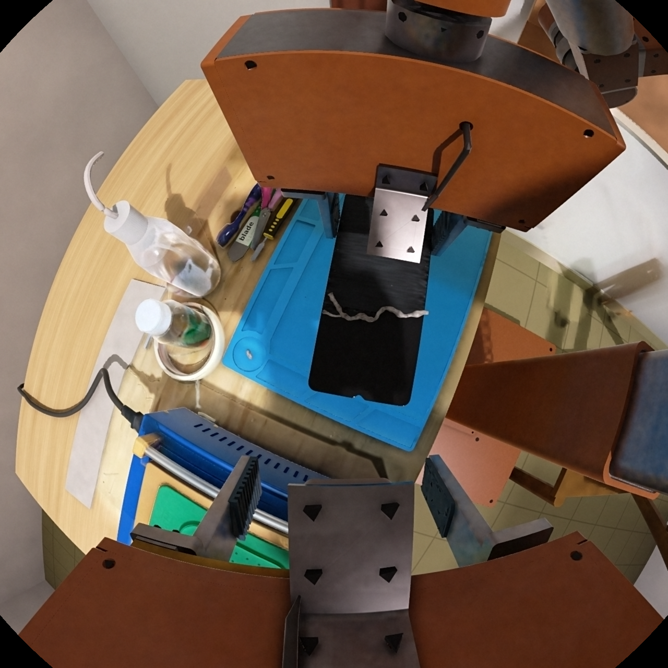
3D dist the wash bottle at [171, 249] to the black power cord at [105, 373]: 20.5 cm
farther from lens, the wash bottle at [171, 249] or the black power cord at [105, 373]: The black power cord
Euclidean the point at [466, 254]–the cream tape roll at [180, 376]: 40.2 cm
nearer item, the point at [466, 254] vs the point at [335, 146]: The point at [335, 146]
distant one of the point at [528, 440], the point at [246, 212]: The point at [246, 212]
dist the point at [246, 212] to the point at [131, 357]: 26.5 cm
estimated depth of the cream tape roll at [180, 376]: 34.3 cm
the point at [131, 357] range from camera: 36.7 cm
